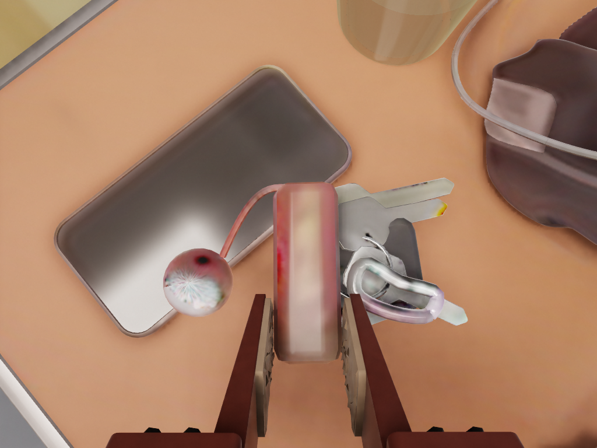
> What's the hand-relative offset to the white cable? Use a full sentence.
From the current fingertip position, the white cable is reached by moving 12.7 cm to the right, 4.7 cm up and 7.3 cm forward.
